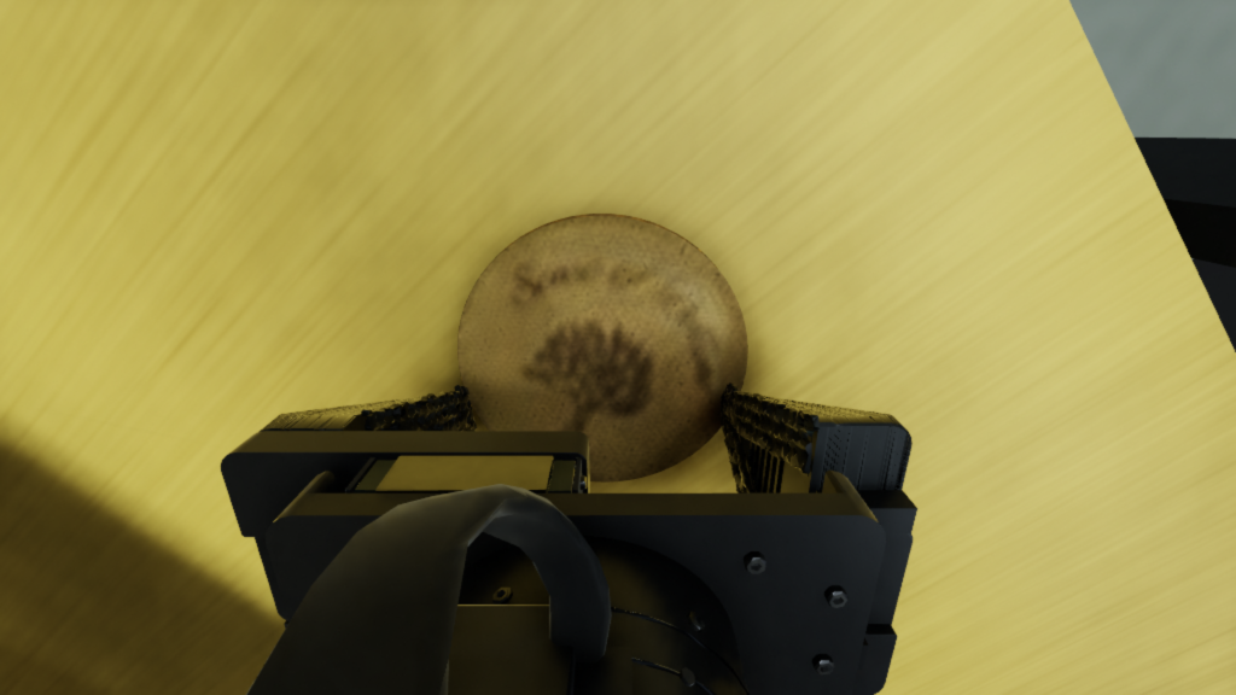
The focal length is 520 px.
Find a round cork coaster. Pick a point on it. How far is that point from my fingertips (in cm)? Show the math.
Where the fingertips would meet: at (598, 407), depth ≈ 18.8 cm
Round cork coaster: at (549, 355), depth ≈ 18.1 cm
Ahead = object depth - fingertip depth = 18.1 - 18.8 = -0.7 cm
Right of the fingertips ≈ -1.7 cm
Down from the fingertips ≈ -1.9 cm
Total distance = sqrt(ahead^2 + right^2 + down^2) = sqrt((-0.7)^2 + (-1.7)^2 + (-1.9)^2) = 2.6 cm
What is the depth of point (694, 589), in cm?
8.4
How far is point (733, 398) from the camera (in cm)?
17.2
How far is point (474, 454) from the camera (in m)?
0.098
